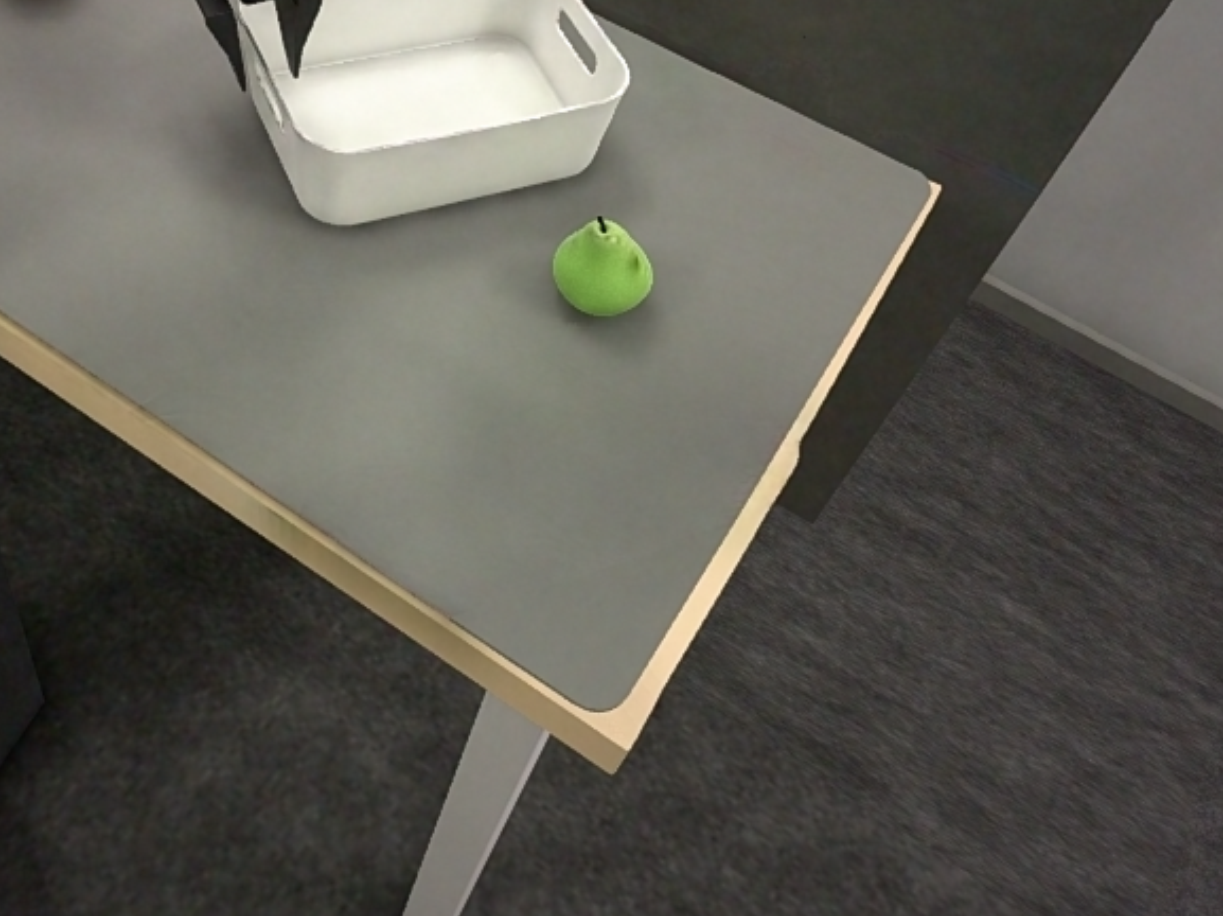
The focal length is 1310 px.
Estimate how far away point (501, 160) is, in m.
1.03
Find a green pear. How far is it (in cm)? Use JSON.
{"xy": [592, 266], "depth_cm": 95.6}
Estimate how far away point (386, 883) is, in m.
1.49
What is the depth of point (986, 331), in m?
2.12
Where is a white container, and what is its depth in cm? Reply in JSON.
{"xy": [463, 22], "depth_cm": 117.0}
